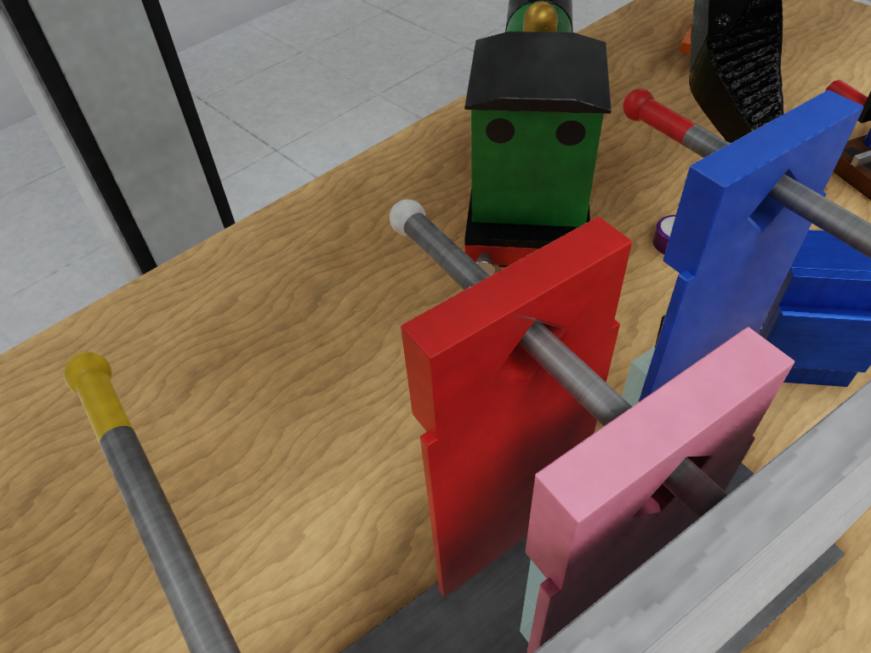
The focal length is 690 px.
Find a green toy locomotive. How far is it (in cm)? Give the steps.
Pixel: (561, 82)
Edge pixels: (464, 108), (603, 114)
Size in pixels = √((603 − 464)² + (114 − 108)²) = 139 px
Physical size ≈ 4.6 cm
Distance = focal length × physical size ÷ size in pixels = 690 × 4.6 ÷ 139 = 22.8 cm
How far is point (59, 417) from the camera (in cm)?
26.4
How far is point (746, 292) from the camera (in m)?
0.159
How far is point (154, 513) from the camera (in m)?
0.092
